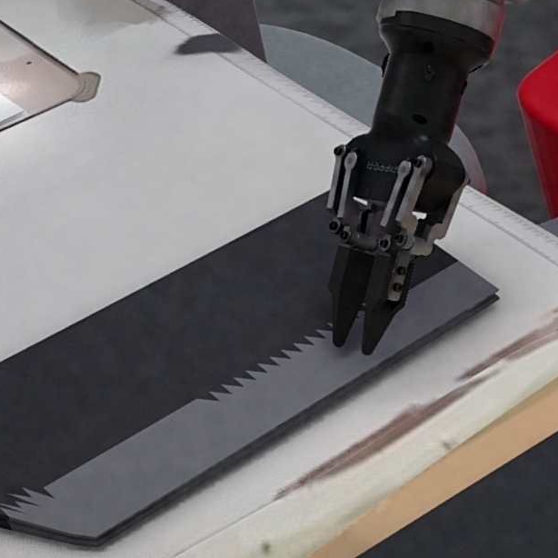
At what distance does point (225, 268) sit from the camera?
1453 millimetres

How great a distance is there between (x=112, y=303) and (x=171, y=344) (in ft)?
0.226

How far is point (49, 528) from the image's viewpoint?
1.264 metres

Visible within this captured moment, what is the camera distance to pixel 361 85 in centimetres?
248.9

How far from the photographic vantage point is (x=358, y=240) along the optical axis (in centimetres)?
136.4

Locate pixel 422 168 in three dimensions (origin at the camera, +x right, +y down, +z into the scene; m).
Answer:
(0.083, -0.064, 1.312)

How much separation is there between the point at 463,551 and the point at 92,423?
9.47 inches

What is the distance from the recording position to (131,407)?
4.393 feet

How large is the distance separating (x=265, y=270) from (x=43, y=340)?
0.491ft

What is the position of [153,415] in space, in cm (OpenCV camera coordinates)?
(-7.4, 8.1, 133.3)

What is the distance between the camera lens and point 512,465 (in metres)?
1.287

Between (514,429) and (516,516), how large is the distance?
75 mm

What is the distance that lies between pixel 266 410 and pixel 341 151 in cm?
16.6

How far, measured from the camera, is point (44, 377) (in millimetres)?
1373

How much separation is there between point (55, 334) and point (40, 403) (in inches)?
2.90

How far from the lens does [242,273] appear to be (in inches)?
56.91

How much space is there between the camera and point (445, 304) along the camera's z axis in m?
1.406

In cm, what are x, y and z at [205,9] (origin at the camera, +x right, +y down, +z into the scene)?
(-7.1, -26.1, 219.5)
